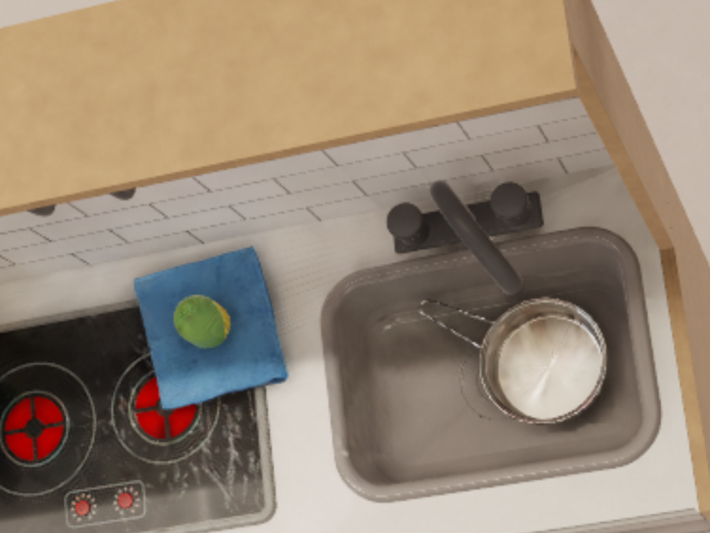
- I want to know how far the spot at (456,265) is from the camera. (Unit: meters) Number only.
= 1.39
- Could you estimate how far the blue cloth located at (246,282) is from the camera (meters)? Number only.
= 1.43
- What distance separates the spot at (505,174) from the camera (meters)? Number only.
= 1.38
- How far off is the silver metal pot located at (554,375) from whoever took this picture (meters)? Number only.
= 1.40
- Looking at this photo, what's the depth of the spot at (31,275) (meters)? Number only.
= 1.49
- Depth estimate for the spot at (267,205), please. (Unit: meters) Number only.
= 1.39
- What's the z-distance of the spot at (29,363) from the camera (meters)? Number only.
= 1.48
